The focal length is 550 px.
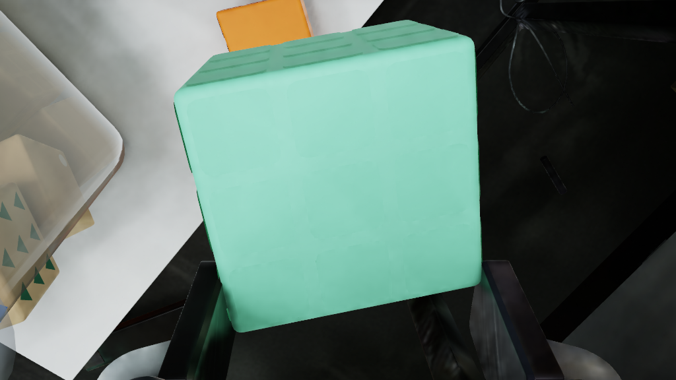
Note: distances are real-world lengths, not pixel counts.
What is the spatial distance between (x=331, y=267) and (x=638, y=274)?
1.251 ft

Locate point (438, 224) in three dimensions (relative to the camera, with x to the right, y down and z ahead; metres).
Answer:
(0.022, 0.008, 0.119)

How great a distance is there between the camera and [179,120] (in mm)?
106

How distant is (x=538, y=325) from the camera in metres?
0.11

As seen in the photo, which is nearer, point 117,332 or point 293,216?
point 293,216

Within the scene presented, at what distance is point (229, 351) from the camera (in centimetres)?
12.8

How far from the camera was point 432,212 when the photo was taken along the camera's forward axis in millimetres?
118

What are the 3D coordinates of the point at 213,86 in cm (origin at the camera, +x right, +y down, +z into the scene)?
(-2.4, -2.0, 10.3)

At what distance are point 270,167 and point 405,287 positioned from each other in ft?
0.14

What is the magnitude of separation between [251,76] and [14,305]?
203 mm

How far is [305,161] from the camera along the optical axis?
4.34 inches

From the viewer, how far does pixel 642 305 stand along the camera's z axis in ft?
1.41

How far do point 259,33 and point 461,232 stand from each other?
26.8cm

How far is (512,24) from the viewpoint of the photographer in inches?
40.76

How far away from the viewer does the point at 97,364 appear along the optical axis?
1.16 metres

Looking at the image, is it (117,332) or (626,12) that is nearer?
(626,12)

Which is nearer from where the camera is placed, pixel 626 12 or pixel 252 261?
pixel 252 261
